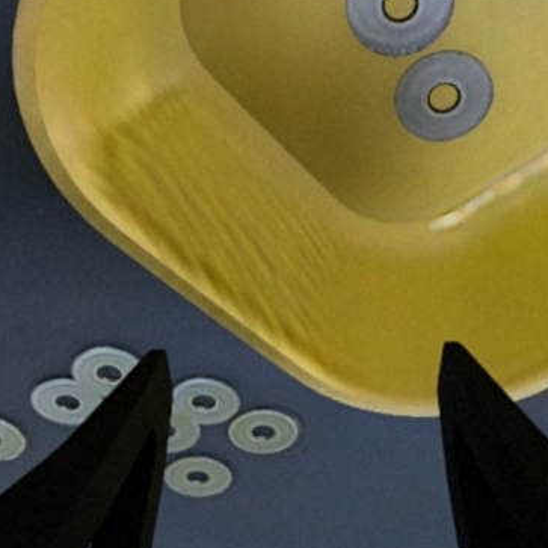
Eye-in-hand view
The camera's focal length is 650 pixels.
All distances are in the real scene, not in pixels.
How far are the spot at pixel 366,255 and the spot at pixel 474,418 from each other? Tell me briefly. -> About 124 millimeters apart.
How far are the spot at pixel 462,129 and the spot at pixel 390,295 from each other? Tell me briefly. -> About 59 millimeters apart.
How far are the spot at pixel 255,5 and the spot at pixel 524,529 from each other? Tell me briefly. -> About 147 millimeters apart.
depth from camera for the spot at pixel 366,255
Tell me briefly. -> It's roughly 224 millimeters from the lens.
